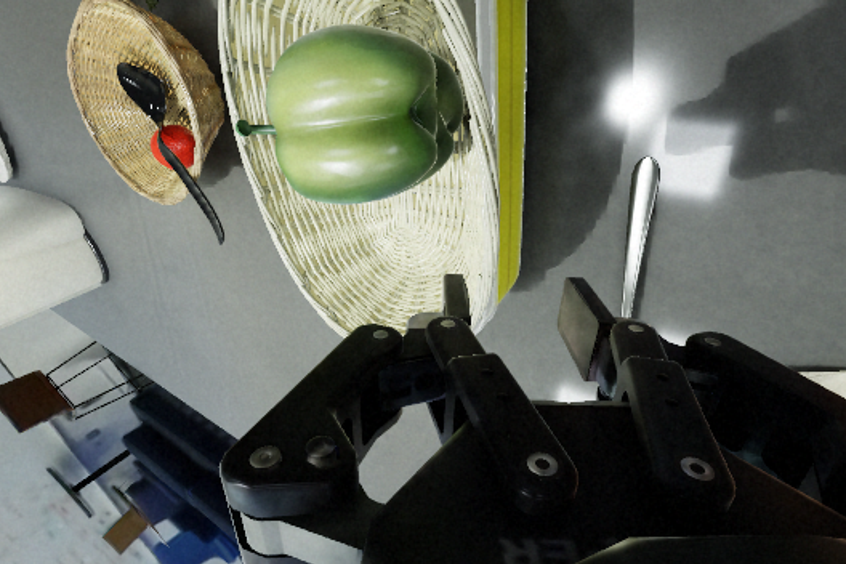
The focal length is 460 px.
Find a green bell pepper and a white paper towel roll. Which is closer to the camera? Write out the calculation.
Green bell pepper: at (338, 92), depth ≈ 18.9 cm
White paper towel roll: at (45, 247), depth ≈ 77.4 cm
Depths: 18.9 < 77.4
Answer: green bell pepper
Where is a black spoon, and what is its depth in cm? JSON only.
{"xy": [148, 95], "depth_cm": 47.0}
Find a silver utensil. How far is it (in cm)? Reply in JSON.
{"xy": [636, 244], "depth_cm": 27.4}
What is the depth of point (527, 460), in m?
0.076
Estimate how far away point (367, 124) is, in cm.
19.5
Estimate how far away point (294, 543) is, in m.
0.082
